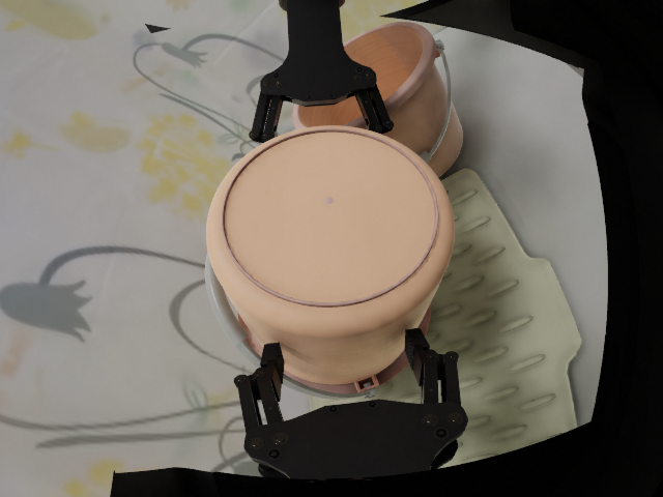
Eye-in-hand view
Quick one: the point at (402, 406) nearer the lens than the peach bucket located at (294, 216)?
Yes
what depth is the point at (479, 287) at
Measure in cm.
29.4 cm
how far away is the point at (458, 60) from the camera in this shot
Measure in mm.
428 mm
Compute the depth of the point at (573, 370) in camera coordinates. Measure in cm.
20.5 cm
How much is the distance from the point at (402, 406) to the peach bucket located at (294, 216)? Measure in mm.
109 mm
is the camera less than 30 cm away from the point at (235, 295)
Yes
